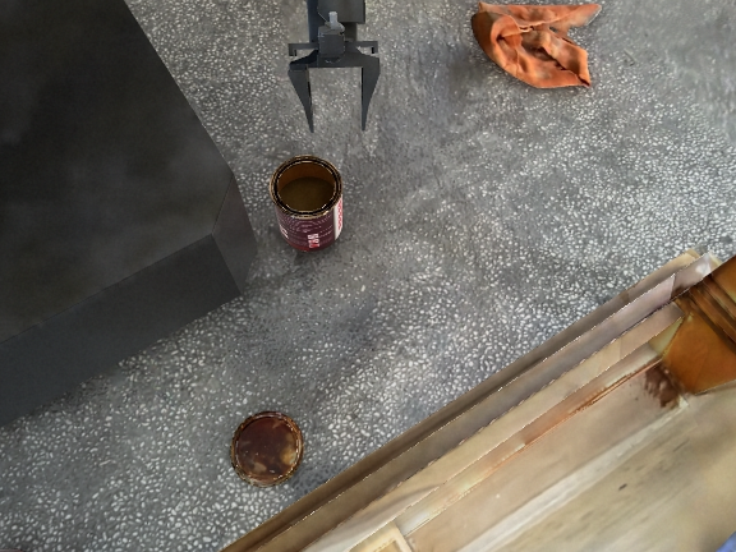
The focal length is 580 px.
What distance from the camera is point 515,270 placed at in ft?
3.169

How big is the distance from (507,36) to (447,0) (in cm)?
15.3

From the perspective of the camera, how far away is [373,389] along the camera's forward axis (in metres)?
0.884

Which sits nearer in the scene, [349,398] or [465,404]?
[465,404]

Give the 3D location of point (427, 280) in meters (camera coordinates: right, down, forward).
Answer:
(0.098, 0.008, 0.954)

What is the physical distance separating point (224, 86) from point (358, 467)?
840mm

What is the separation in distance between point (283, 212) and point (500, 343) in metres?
0.394

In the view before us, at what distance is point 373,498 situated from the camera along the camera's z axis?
17.54 inches

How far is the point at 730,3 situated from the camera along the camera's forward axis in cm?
119.4

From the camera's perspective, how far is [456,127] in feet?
3.508

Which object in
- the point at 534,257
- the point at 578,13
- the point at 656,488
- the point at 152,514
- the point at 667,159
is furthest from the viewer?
the point at 578,13

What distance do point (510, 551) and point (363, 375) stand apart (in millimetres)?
461

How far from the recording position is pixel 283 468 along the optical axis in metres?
0.835

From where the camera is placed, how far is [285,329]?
3.000 feet

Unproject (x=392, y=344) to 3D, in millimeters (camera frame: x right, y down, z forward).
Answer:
(39, 107, 911)

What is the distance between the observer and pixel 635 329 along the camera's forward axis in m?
0.451

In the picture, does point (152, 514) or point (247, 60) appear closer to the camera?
point (152, 514)
